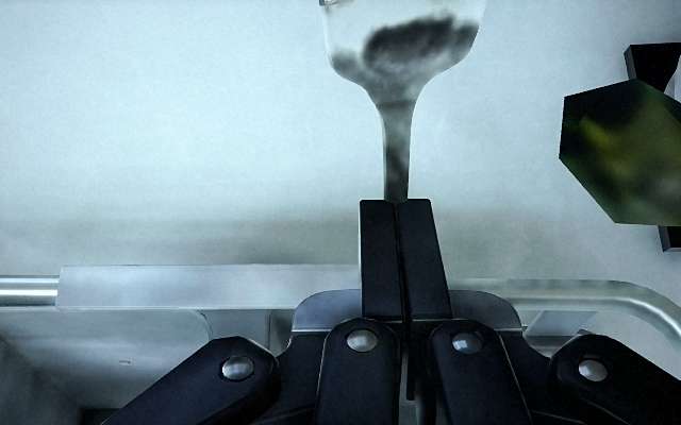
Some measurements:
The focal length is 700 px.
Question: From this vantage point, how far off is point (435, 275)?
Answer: Its depth is about 12.5 cm.

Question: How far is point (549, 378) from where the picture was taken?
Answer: Its depth is about 10.5 cm.

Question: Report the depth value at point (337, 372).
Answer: About 10.3 cm.

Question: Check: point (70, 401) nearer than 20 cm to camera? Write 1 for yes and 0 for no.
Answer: 0

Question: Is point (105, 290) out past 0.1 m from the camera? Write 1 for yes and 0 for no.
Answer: 1

